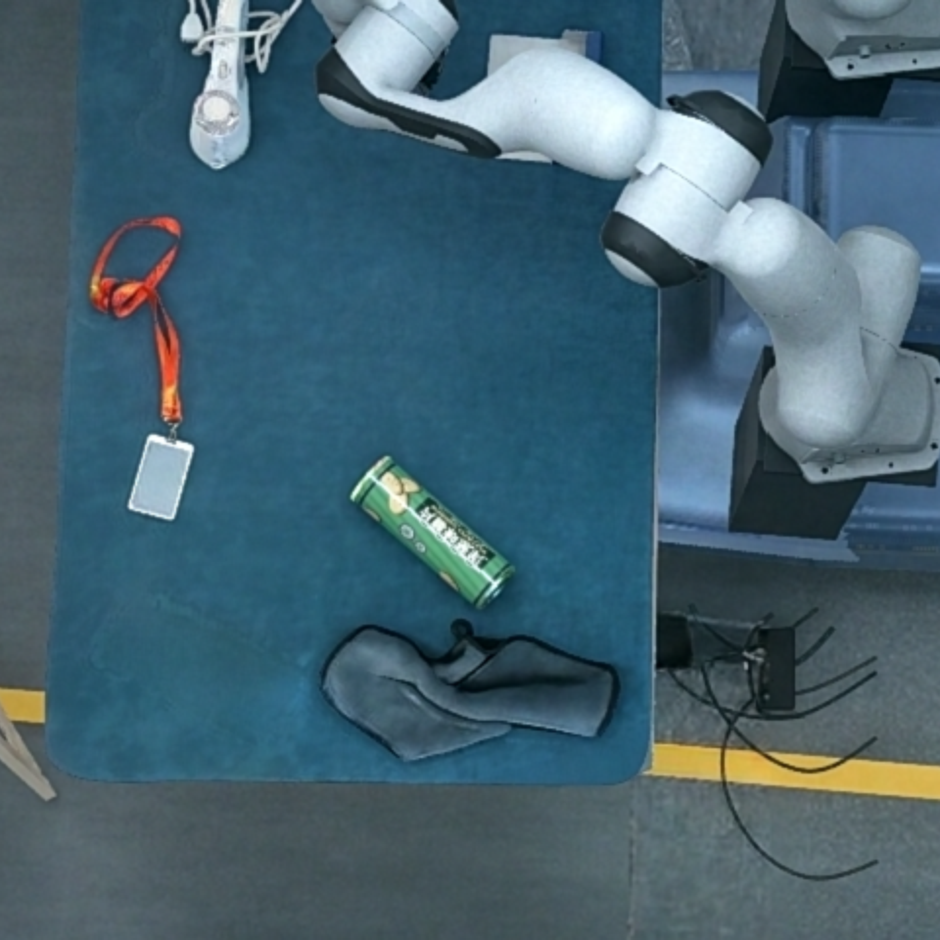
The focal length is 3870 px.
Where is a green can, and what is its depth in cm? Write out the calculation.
Pixel: (457, 564)
Endpoints: (370, 477), (499, 590)
Span in the image = √((499 - 370)² + (590 - 477)²) = 171 px
Physical span ≈ 20.0 cm
Depth = focal length × physical span / span in the image = 3870 × 20.0 / 171 = 452.6 cm
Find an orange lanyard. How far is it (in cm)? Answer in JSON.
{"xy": [171, 367], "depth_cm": 457.7}
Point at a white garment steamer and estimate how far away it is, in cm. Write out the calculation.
Pixel: (224, 132)
Endpoints: (220, 39), (220, 167)
Span in the image = 167 - 39 = 128 px
Physical span ≈ 15.7 cm
Depth = focal length × physical span / span in the image = 3870 × 15.7 / 128 = 474.7 cm
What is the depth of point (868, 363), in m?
4.19
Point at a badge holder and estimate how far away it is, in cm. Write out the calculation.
Pixel: (155, 480)
Endpoints: (150, 514), (176, 423)
Span in the image = √((176 - 150)² + (514 - 423)²) = 95 px
Physical span ≈ 11.3 cm
Depth = focal length × physical span / span in the image = 3870 × 11.3 / 95 = 460.3 cm
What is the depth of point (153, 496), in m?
4.55
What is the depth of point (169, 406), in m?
4.56
